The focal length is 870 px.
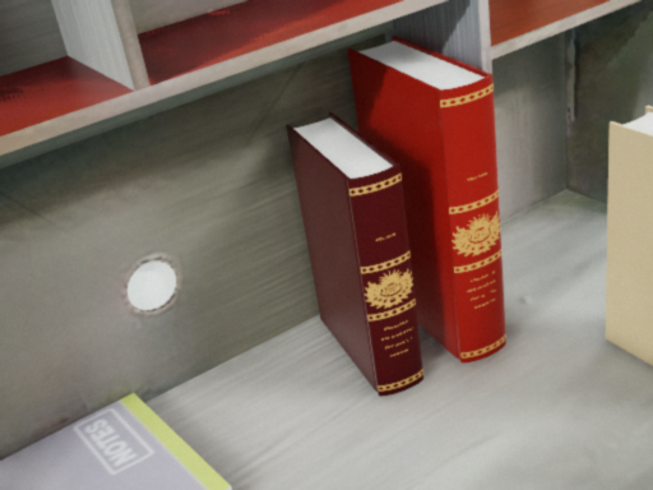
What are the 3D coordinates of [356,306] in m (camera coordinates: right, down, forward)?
(0.027, 0.056, 0.788)

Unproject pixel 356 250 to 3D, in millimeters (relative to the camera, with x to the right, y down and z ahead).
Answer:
(26, 5, 739)

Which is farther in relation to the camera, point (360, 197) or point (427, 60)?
point (427, 60)

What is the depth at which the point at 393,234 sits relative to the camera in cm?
73.2

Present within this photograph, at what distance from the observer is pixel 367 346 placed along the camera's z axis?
2.602 ft

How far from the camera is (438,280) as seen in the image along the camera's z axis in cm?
82.0

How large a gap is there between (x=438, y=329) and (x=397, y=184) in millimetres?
203

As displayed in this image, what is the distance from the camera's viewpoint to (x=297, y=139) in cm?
79.9

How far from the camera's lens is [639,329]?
2.586 ft

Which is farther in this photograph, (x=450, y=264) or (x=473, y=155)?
(x=450, y=264)

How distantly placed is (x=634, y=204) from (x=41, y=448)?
0.567 metres

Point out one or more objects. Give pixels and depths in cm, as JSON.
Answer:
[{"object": "dark maroon book", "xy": [337, 197], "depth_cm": 74.0}]

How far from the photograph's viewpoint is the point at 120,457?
0.758 m

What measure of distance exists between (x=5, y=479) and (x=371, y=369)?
33.9 cm

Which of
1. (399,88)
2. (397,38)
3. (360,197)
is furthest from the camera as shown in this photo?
(397,38)

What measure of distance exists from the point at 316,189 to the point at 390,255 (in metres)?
0.101

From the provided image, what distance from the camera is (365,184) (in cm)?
70.1

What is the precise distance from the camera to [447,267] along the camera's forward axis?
0.793m
